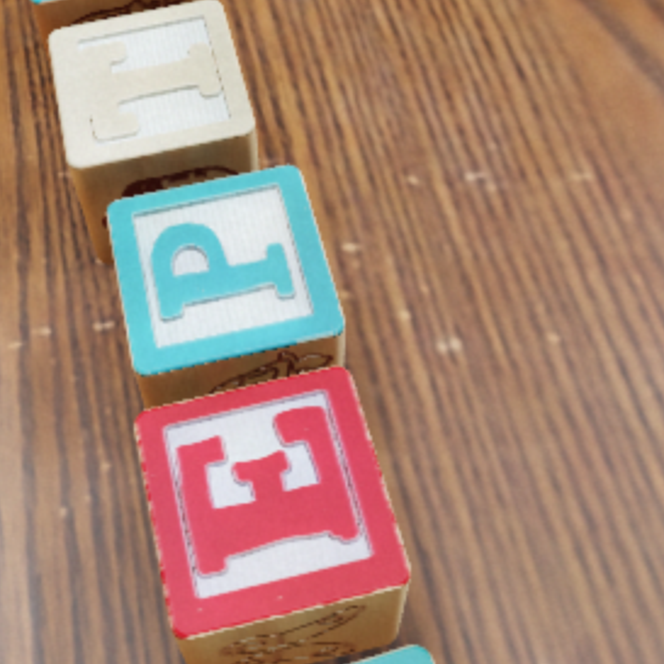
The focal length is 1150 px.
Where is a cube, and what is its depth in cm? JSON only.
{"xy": [283, 465], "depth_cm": 14.7}
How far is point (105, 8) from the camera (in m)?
0.200
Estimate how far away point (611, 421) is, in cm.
17.9
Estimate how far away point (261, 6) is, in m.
0.233
